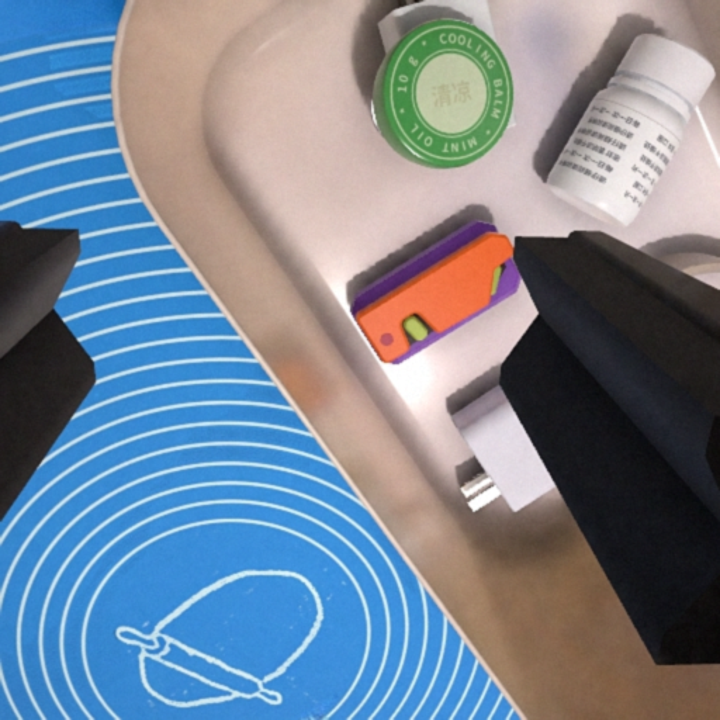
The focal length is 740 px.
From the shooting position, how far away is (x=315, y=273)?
298 millimetres

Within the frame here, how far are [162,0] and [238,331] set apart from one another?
0.264 feet

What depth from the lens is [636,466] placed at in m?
0.068

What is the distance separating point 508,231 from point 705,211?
85 millimetres

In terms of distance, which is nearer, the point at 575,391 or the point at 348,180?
the point at 575,391

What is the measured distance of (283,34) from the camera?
26.9cm

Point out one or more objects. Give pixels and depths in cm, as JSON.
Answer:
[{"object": "white pill bottle", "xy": [602, 161], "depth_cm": 26.4}]

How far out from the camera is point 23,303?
0.257 ft

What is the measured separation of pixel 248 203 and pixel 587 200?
4.96 inches

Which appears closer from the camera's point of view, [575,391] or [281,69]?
[575,391]

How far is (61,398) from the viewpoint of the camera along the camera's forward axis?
90 mm

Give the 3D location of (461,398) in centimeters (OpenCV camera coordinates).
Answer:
(4.5, 1.7, 32.3)

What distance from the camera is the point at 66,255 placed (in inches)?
3.58

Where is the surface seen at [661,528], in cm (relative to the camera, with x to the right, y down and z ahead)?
(2.5, 1.4, 6.2)

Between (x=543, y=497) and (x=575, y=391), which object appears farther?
(x=543, y=497)

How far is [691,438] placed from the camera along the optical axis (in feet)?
0.171

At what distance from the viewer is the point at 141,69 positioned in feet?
0.593

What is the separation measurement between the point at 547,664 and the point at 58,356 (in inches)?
9.68
